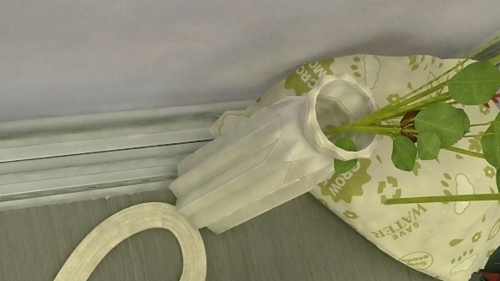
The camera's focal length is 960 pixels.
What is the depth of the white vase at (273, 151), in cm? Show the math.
Physical size ≈ 7.8 cm
Edges: (253, 114), (298, 196)
Apparent size = √((298 − 253)² + (196 − 114)²) = 94 px
Distance = focal length × physical size ÷ apparent size = 960 × 7.8 ÷ 94 = 79.7 cm
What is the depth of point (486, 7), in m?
0.946
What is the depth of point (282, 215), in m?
0.968
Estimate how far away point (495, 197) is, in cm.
56.0
